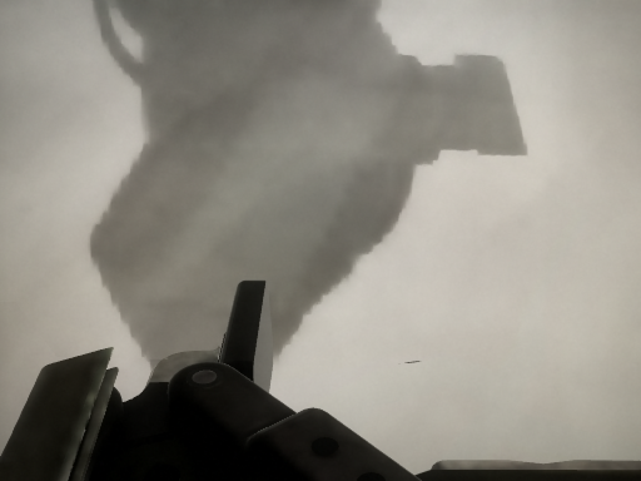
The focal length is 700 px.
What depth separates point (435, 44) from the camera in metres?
0.387

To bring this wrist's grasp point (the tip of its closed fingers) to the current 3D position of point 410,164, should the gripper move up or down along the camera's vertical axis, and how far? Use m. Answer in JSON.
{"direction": "up", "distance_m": 0.048}

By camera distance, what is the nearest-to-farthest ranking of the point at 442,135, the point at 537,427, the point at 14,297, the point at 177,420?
the point at 177,420 → the point at 537,427 → the point at 14,297 → the point at 442,135

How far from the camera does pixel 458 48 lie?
38.4cm

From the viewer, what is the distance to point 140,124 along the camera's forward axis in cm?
36.2

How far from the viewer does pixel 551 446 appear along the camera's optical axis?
262 mm

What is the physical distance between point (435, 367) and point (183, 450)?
0.184 m

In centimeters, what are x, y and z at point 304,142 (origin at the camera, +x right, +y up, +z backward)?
(-0.8, 4.9, -35.1)

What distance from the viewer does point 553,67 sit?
373 mm

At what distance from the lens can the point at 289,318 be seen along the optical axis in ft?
0.971

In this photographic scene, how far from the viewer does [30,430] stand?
0.095m

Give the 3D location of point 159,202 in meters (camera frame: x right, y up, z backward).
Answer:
(-0.076, 0.018, -0.334)

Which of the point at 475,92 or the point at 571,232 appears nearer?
the point at 571,232

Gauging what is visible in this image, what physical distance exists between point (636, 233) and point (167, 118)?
0.234m

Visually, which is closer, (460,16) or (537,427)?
(537,427)

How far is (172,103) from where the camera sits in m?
0.370

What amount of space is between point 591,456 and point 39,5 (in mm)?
383

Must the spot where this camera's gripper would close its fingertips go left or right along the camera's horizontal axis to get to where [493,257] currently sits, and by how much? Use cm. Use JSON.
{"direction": "right", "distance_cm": 4.4}

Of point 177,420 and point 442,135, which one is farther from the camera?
point 442,135

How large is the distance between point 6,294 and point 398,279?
0.172 meters

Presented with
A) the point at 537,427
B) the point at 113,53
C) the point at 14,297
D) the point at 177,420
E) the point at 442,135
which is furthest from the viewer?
the point at 113,53

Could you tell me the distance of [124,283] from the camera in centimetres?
30.9

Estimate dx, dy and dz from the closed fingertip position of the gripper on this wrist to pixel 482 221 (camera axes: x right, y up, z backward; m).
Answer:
(0.042, 0.020, -0.149)

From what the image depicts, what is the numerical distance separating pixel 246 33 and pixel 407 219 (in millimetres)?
156

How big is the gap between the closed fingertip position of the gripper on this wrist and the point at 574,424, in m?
0.129

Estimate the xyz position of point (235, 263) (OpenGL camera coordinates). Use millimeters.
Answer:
(-38, -10, -312)

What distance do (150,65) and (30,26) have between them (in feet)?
0.275
